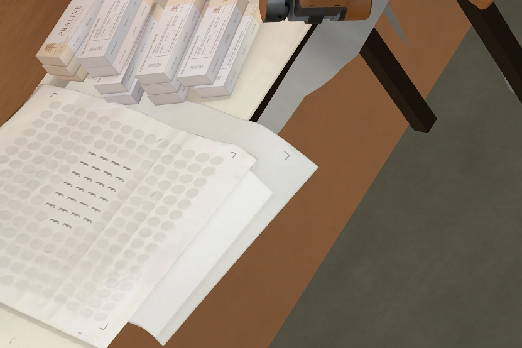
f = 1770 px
Length of the white sheet located at <178, 274>?

roughly 0.25 m

Quick one: depth of the white sheet located at <178, 274>?

roughly 2.29 m

Estimate how far from the lens the white box located at <112, 36> is.

roughly 2.53 m

How far into the scene is the sticker sheet located at <90, 259>, counting from the camera?

roughly 2.37 m

